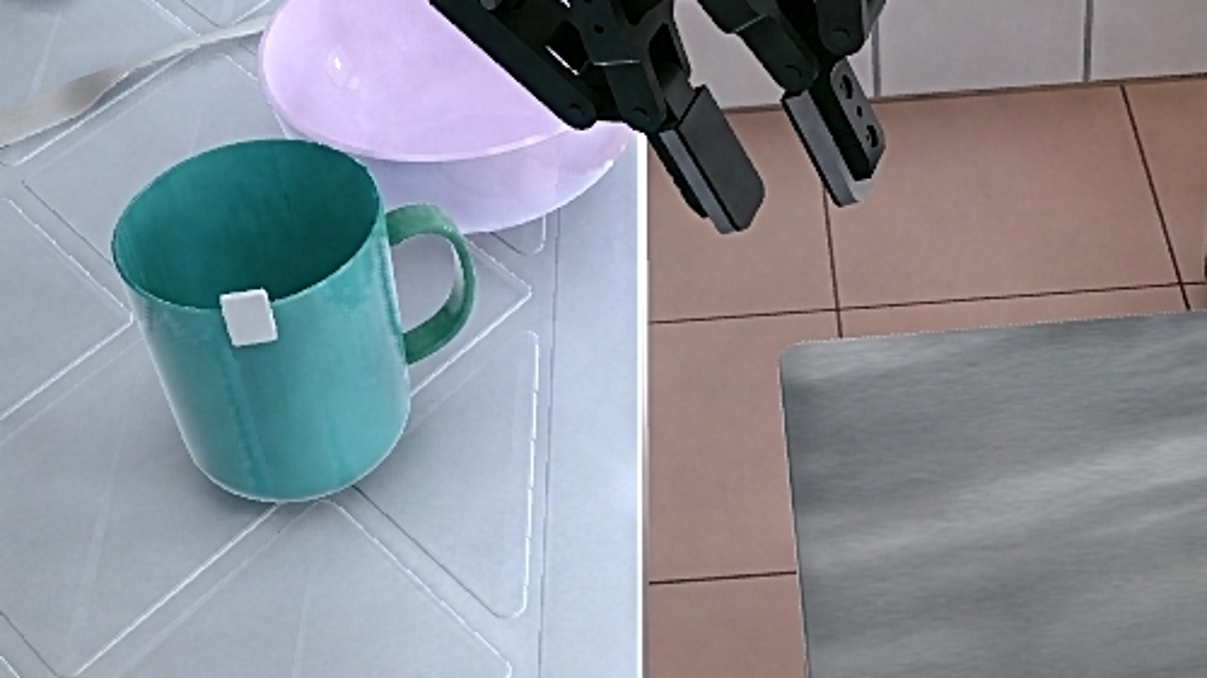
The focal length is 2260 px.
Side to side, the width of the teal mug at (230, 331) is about 0.106 m.
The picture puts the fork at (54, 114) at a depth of 0.923 m.
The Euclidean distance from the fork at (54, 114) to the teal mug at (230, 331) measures 0.284 m.
